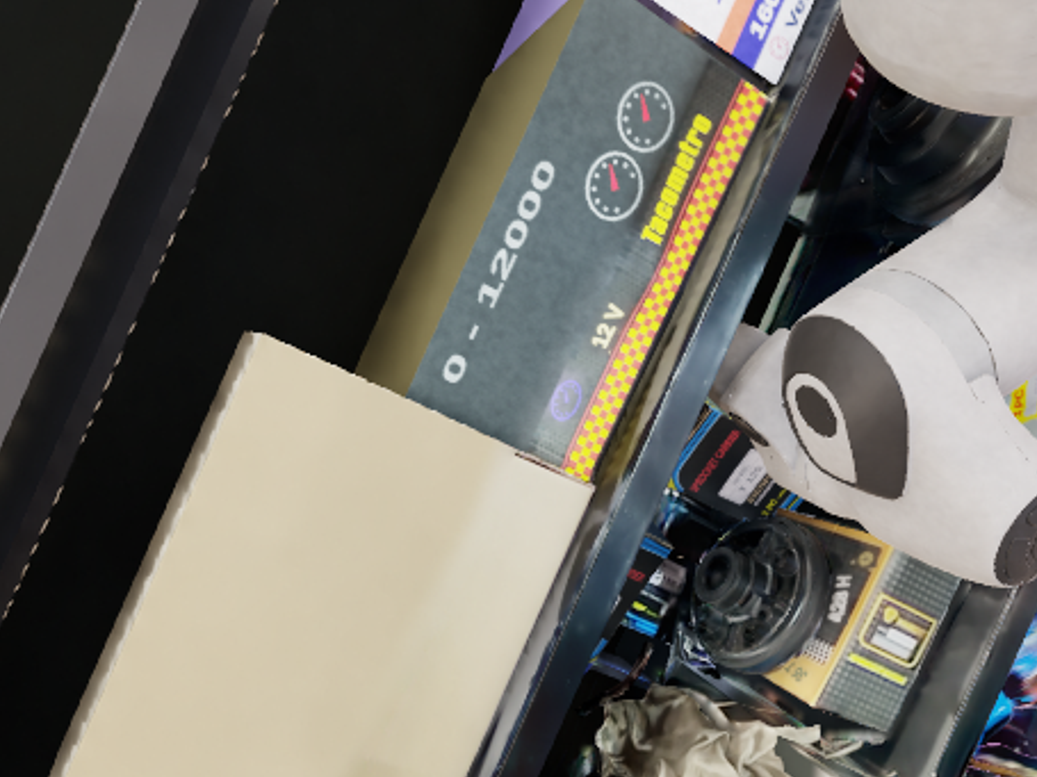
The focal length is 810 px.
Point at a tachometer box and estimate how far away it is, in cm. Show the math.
Location: (589, 115)
Endpoints: (473, 428), (662, 18)
Apparent span = √((662 − 473)² + (428 − 18)²) = 451 px
Actual span ≈ 25.8 cm
Distance from the camera = focal length × actual span / apparent span = 810 × 25.8 / 451 = 46.3 cm
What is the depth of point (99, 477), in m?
0.80
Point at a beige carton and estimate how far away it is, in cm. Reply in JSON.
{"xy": [336, 636], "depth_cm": 46.6}
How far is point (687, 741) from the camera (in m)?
0.64
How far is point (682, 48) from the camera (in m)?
0.47
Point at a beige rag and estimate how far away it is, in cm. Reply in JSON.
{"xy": [659, 737], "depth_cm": 67.1}
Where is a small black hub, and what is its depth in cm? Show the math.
Location: (737, 598)
Endpoints: (723, 665), (794, 521)
Apparent span = √((794 − 723)² + (665 − 521)²) = 161 px
Actual span ≈ 12.4 cm
Distance from the camera = focal length × actual span / apparent span = 810 × 12.4 / 161 = 62.4 cm
